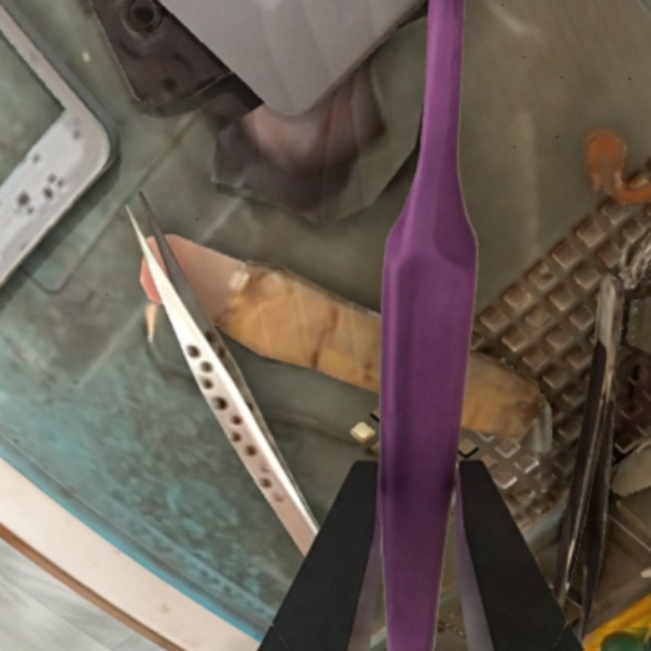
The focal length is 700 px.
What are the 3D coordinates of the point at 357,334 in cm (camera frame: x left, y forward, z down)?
(-0.8, 16.3, 0.2)

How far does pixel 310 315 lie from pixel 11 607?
1.65 m

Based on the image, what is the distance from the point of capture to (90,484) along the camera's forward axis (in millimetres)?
202

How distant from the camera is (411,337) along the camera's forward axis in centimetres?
10.7

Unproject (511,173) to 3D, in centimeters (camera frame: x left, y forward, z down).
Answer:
(-4.0, 14.6, -3.3)

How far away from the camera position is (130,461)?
196 mm

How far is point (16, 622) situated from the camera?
58.81 inches

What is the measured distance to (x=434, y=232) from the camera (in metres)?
0.10

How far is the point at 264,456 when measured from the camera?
0.584ft

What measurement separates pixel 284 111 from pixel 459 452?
9.9 centimetres

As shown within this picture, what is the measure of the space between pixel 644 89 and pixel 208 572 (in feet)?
0.61

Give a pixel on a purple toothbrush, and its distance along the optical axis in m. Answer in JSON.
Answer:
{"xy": [434, 301], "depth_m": 0.104}

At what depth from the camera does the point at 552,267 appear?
0.15m

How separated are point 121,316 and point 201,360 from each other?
2.7cm

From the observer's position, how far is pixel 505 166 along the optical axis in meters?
0.15
